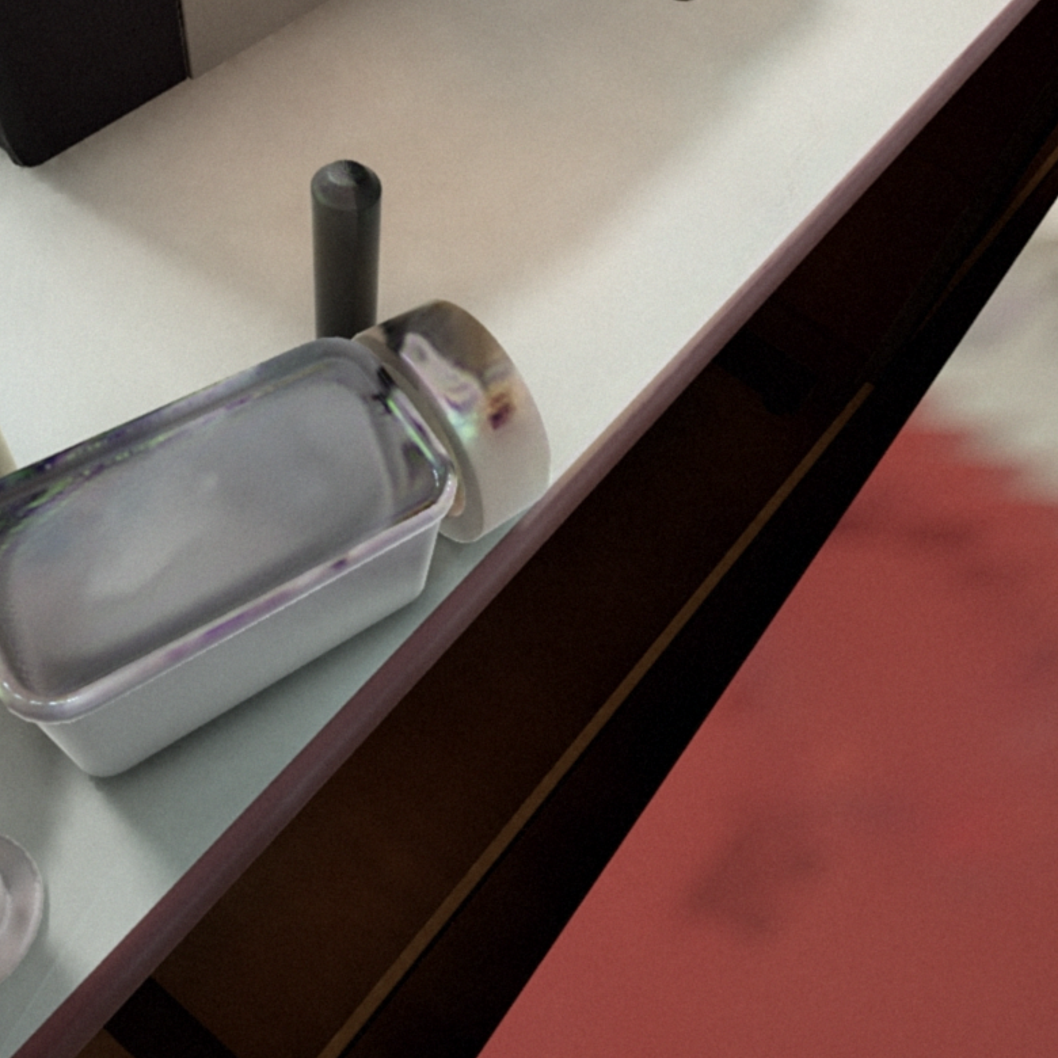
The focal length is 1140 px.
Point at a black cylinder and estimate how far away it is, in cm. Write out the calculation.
Pixel: (358, 213)
Endpoints: (312, 249), (379, 249)
Apparent size = 379 - 312 = 67 px
Actual size ≈ 1.9 cm
Distance from the camera = focal length · actual size / apparent size = 1140 · 1.9 / 67 = 32.3 cm
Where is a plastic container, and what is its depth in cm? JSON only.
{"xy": [175, 621], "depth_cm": 25.9}
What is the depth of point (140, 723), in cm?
27.4
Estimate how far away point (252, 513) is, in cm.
27.9
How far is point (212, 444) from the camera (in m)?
0.29
